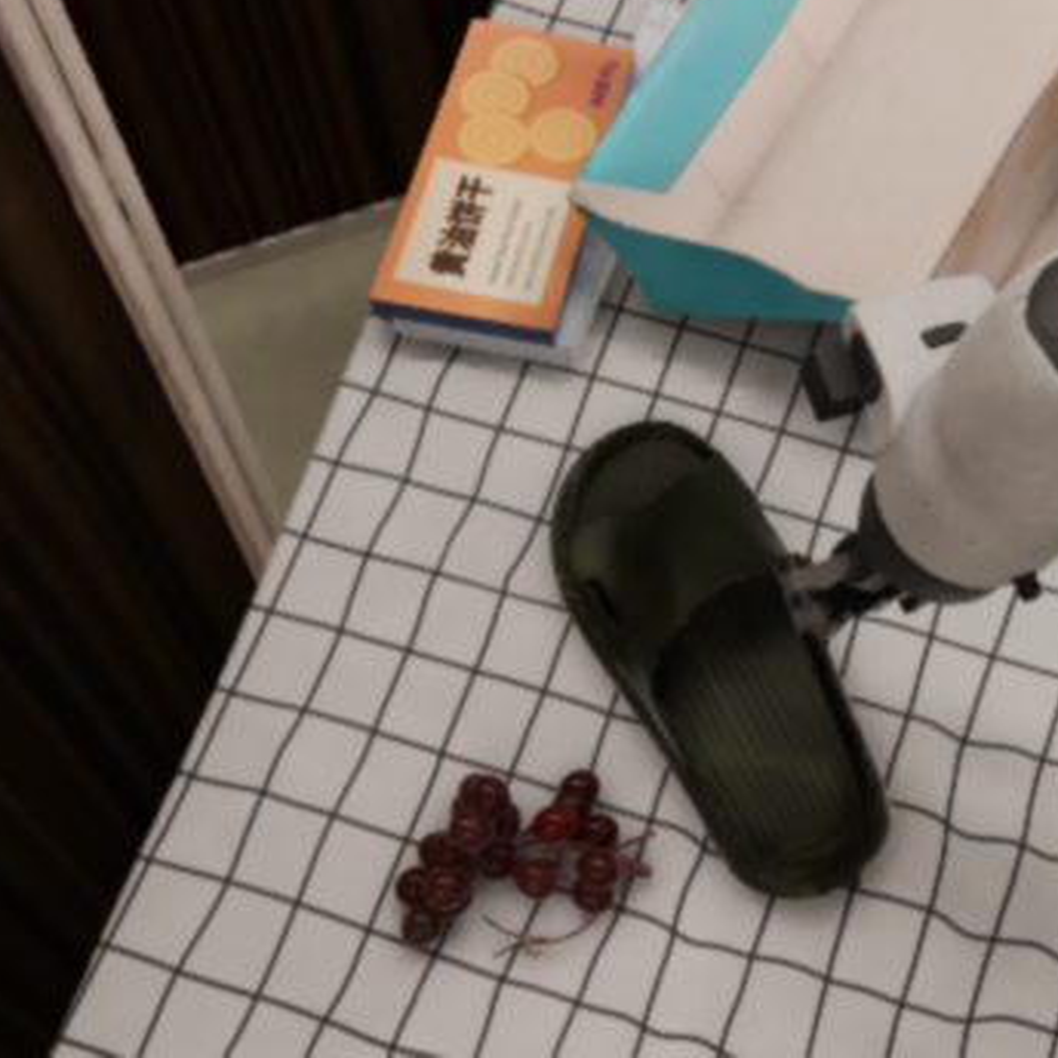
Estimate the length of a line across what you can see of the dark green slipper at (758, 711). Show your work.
Physical size ~ 27.7 cm
Opposite edges: (592, 443), (858, 872)
Size in the image = sqrt((858 - 592)**2 + (872 - 443)**2) = 505 px
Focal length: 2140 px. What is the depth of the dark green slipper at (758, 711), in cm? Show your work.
Depth = focal length * physical size / size in the image = 2140 * 27.7 / 505 = 117.4 cm
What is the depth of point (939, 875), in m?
1.08
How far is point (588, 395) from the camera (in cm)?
120.0
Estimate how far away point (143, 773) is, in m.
1.37
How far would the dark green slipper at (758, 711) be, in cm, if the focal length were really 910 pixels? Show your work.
Depth = focal length * physical size / size in the image = 910 * 27.7 / 505 = 49.9 cm
